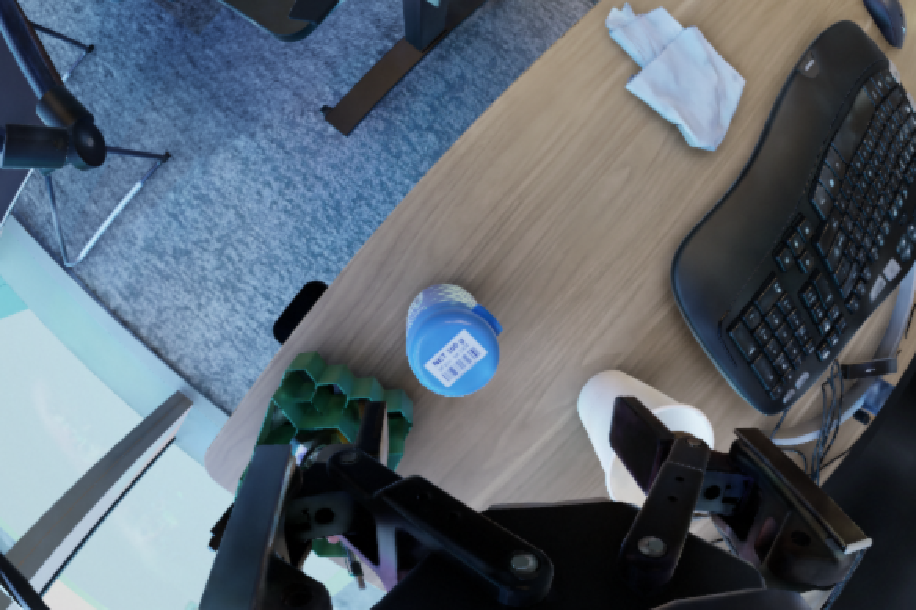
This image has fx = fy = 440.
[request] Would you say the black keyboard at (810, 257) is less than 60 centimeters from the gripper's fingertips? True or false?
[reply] True
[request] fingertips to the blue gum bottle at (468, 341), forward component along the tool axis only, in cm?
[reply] Around 8.0 centimeters
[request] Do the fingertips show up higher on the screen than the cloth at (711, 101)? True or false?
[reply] False
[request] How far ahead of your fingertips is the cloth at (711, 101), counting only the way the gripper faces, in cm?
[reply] Around 17.1 centimeters
